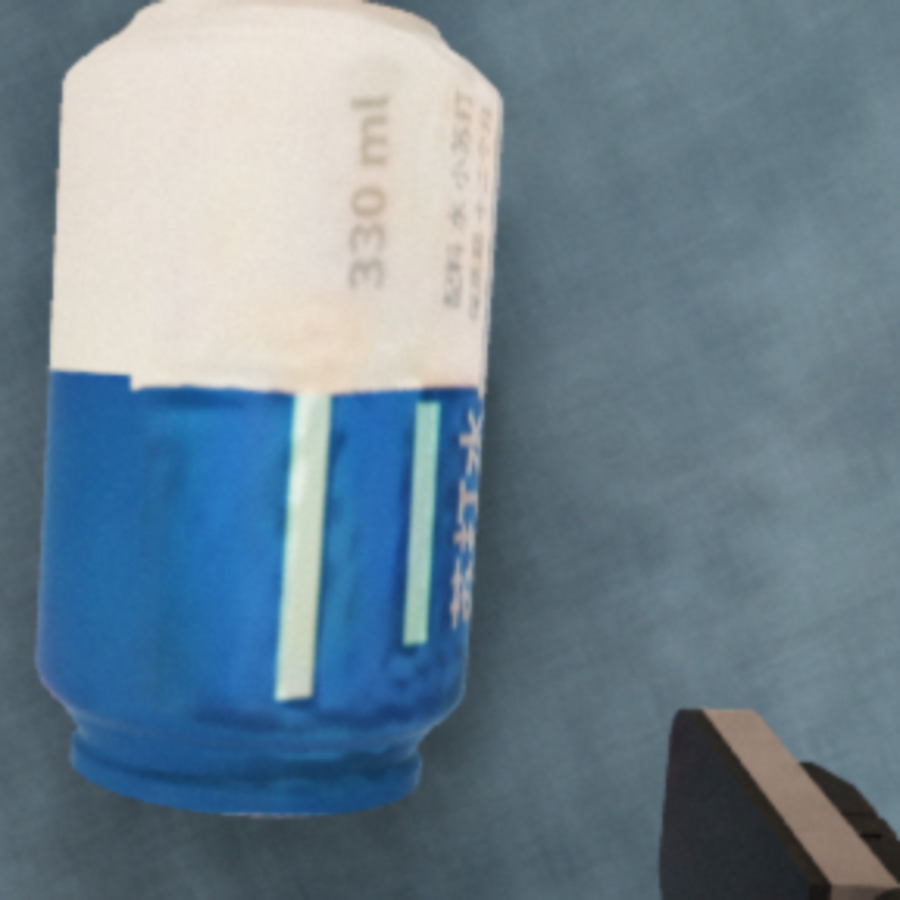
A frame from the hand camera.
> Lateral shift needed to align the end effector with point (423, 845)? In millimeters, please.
Right: 31 millimeters
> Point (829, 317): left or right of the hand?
Right
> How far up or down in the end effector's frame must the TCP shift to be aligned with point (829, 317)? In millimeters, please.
Up: 32 millimeters
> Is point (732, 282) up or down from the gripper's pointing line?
Up
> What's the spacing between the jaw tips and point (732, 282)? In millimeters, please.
Roughly 147 millimeters
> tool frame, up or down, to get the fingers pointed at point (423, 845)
Down
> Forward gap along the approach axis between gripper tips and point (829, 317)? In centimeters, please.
Roughly 11 centimeters
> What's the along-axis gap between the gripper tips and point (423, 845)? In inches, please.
Roughly 4 inches
